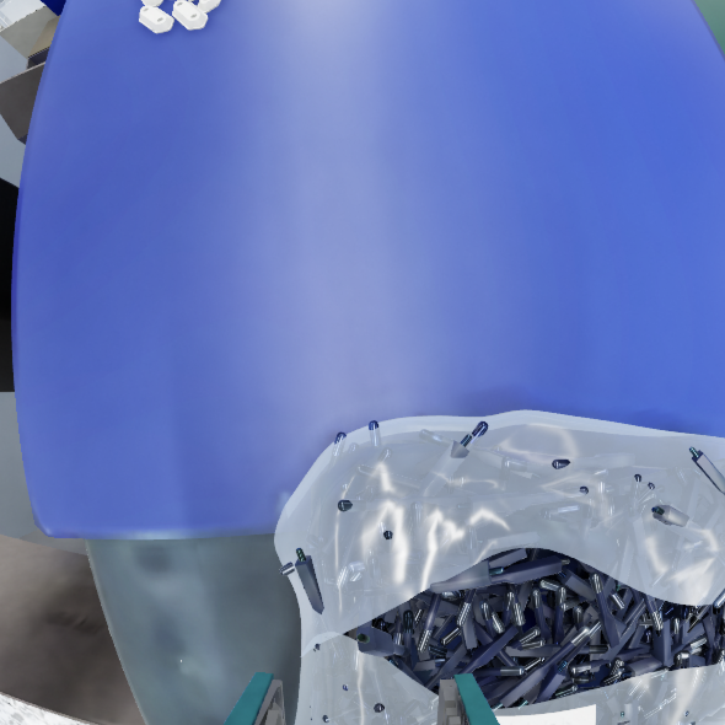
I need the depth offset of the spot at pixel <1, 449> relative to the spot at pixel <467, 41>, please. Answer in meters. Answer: About 0.767 meters
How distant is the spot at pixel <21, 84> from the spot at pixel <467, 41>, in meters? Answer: About 0.696 meters
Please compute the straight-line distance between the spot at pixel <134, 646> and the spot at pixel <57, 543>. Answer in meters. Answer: About 0.708 meters
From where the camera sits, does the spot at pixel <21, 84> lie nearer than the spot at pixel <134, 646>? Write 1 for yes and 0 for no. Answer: 0
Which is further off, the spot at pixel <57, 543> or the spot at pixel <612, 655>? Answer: The spot at pixel <57, 543>
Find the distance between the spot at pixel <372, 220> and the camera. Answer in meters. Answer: About 0.177 meters
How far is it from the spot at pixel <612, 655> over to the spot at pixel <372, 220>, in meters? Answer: About 0.206 meters
